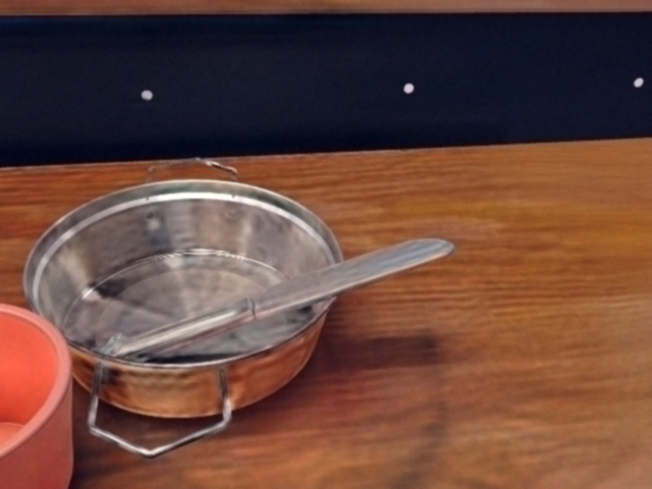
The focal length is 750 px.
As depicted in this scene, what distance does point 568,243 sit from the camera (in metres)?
0.315

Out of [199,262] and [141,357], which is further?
[199,262]

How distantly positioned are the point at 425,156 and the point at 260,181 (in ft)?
0.284

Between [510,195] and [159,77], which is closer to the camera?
[510,195]

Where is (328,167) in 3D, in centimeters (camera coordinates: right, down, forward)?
(0.1, -3.7, 35.8)

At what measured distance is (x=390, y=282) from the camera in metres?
0.286

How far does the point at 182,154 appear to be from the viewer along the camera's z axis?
0.551m

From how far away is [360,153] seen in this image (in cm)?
37.2

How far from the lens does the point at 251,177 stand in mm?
346

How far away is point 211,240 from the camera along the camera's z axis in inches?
11.38

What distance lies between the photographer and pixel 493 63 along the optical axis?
0.558 m

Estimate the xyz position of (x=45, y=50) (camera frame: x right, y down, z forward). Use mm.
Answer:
(-184, -127, 489)

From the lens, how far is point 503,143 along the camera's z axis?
0.601 metres

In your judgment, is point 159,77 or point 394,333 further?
point 159,77

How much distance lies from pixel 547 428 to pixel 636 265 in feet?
0.350

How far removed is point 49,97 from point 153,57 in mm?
76

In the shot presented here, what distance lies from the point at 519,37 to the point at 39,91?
342mm
